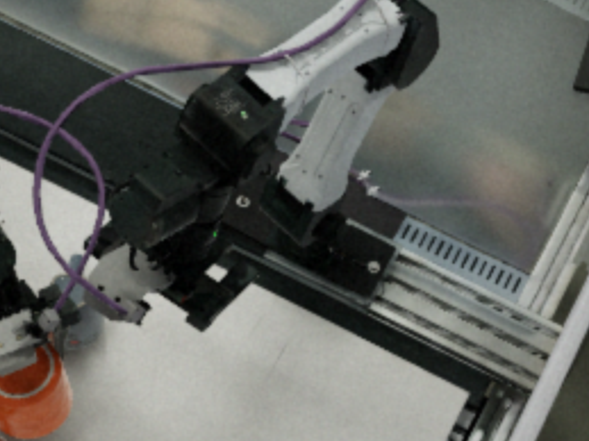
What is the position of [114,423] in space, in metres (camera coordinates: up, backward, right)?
(-0.224, -1.909, -0.198)

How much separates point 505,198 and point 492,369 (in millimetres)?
218

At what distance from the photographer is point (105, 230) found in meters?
1.666

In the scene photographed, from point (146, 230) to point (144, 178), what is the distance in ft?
0.158

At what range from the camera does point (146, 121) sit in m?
2.071

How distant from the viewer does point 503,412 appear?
1998 millimetres

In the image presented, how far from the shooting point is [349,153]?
1.825 metres

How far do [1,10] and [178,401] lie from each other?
549 mm

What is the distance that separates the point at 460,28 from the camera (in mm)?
2151

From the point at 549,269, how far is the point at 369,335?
0.233 meters

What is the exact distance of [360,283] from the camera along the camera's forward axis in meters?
1.989

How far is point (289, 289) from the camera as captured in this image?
2008mm

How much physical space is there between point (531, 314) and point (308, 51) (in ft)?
1.836

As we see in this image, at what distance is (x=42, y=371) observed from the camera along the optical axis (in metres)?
1.787

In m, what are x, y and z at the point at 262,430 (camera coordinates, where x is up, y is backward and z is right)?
(-0.234, -1.915, -0.035)

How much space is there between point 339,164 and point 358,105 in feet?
0.322

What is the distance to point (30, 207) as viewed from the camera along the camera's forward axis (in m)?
2.015

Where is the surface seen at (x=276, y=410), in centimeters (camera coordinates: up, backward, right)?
(-21.2, -192.6, -2.0)
